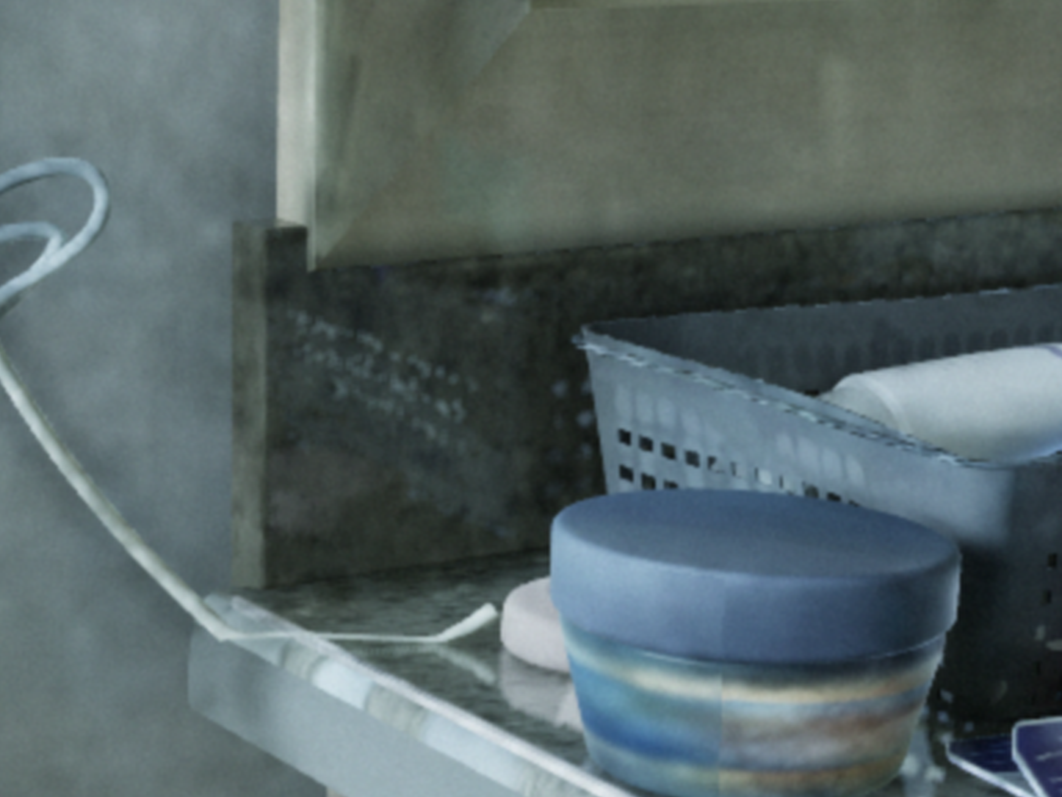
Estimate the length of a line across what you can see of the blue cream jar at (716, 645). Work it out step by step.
Real span ~ 7.2 cm
Opposite edges: (562, 633), (936, 664)
Span in the image = sqrt((936 - 562)**2 + (664 - 633)**2) = 375 px
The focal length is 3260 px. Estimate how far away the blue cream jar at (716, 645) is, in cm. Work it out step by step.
Depth = focal length * real span / span in the image = 3260 * 7.2 / 375 = 62.6 cm
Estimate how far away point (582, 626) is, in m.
0.63
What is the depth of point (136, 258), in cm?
74.0
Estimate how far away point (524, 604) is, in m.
0.72
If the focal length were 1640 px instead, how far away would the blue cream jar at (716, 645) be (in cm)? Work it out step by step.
Depth = focal length * real span / span in the image = 1640 * 7.2 / 375 = 31.5 cm
